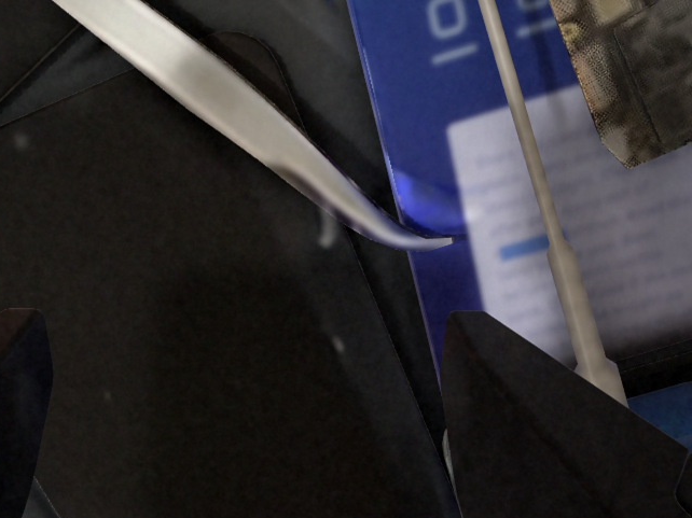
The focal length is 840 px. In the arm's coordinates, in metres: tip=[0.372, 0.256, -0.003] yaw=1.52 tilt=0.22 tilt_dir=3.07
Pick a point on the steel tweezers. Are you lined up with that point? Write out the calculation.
Steel tweezers: pixel (155, 52)
Where the gripper would land: (257, 219)
Gap right in the picture: about -0.017 m
Gap up in the picture: about 0.032 m
Picture right, in the arm's axes = (cos(yaw), sin(yaw)) = (cos(1.52), sin(1.52)) = (0.051, 0.999)
Picture up, in the arm's axes = (-sin(yaw), cos(yaw)) = (-0.999, 0.051)
Move = gap right * picture right + gap up * picture up = -0.017 * (0.051, 0.999) + 0.032 * (-0.999, 0.051) = (-0.033, -0.015) m
Goal = tip + move = (0.372, 0.256) + (-0.033, -0.015) = (0.339, 0.241) m
Length of the move = sqrt((-0.033)^2 + (-0.015)^2) = 0.036 m
Lined up (within 0.02 m)? 0.036 >= 0.02, so no
